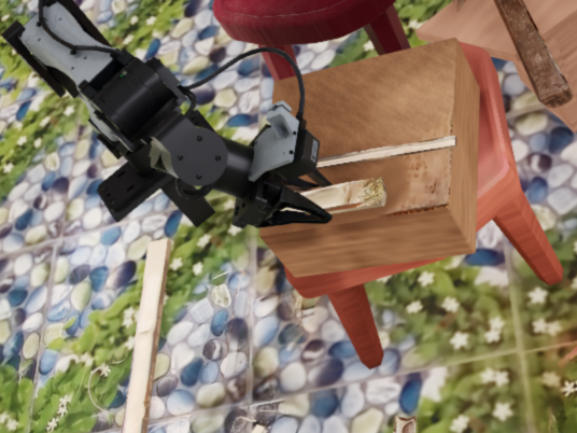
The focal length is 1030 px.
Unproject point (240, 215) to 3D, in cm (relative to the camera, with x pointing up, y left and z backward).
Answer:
(0.1, 5.1, -109.4)

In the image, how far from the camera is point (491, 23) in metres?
1.397

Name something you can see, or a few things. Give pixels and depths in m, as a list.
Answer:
- short pale bamboo offcut (329, 195): 1.146 m
- brown wooden block (417, 184): 1.115 m
- rusty brown hammer (559, 92): 1.256 m
- wide pale strip (140, 421): 1.547 m

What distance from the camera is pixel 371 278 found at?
125.5 cm

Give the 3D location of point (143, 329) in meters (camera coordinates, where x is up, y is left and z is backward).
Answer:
(-0.180, 0.232, -1.643)

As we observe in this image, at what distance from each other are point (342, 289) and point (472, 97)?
28.0 cm

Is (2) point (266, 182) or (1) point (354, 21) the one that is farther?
(1) point (354, 21)

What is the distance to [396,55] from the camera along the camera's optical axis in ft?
4.041

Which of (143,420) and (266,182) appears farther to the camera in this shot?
(143,420)

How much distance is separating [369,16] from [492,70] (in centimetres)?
19.6

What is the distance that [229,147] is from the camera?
3.558 ft

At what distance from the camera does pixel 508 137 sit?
1.270m

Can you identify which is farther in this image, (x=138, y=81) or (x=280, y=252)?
(x=280, y=252)

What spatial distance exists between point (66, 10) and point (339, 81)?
335 mm

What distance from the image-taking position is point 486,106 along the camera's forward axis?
4.164 ft

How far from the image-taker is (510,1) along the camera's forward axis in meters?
1.367

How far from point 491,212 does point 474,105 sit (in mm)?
131

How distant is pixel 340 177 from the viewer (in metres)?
1.167
